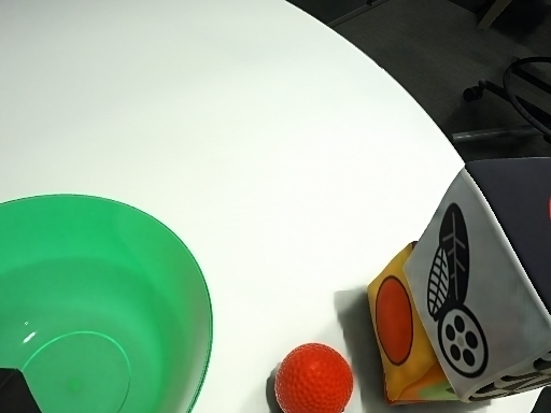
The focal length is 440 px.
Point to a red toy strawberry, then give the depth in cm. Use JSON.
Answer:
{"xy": [301, 379], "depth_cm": 23.3}

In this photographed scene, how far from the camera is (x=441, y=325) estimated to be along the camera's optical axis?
207 millimetres

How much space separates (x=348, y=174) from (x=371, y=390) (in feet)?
0.606

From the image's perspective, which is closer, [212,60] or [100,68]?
[100,68]

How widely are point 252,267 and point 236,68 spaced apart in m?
0.240

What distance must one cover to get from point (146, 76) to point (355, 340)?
1.034 ft

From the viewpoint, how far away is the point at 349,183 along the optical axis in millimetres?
389

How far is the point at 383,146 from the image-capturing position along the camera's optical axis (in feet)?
1.395

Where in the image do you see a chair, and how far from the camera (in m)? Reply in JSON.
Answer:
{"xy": [538, 128], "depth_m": 1.292}

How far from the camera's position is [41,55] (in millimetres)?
434

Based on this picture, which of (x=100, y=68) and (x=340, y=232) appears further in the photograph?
(x=100, y=68)

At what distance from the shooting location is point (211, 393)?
0.265 meters

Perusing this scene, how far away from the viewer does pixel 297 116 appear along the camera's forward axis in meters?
0.434

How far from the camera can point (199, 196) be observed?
1.166 feet

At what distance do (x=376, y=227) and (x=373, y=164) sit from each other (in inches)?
2.88

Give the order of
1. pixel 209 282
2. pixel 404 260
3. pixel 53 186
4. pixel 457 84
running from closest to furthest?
pixel 404 260, pixel 209 282, pixel 53 186, pixel 457 84

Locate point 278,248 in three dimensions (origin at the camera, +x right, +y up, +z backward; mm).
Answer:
(2, -32, -335)

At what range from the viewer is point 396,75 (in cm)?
182.0

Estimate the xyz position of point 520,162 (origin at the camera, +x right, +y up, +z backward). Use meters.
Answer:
(0.105, 0.019, -0.191)
